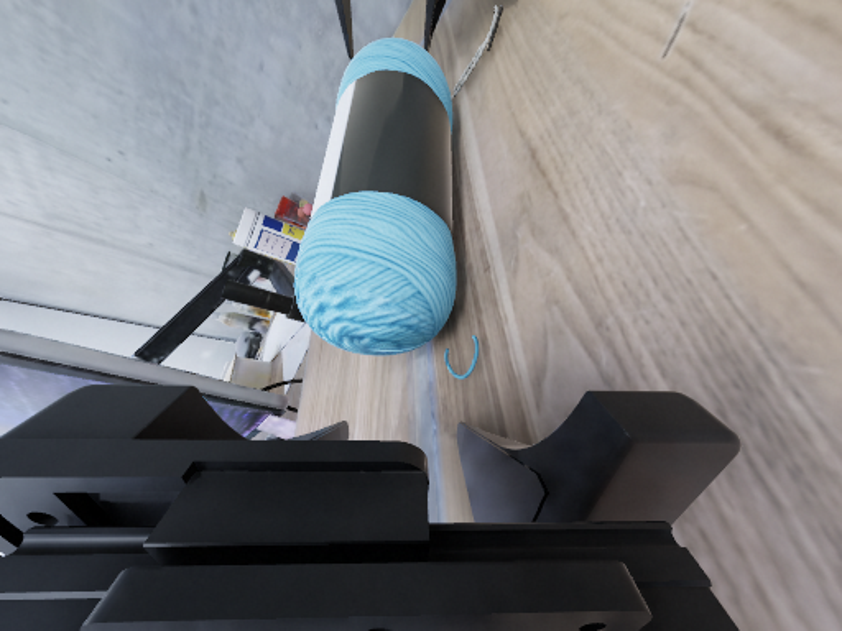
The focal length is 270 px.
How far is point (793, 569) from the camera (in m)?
0.070
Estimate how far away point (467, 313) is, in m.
0.182
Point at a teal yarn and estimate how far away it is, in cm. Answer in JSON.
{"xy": [385, 276], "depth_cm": 13.7}
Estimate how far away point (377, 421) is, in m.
0.227
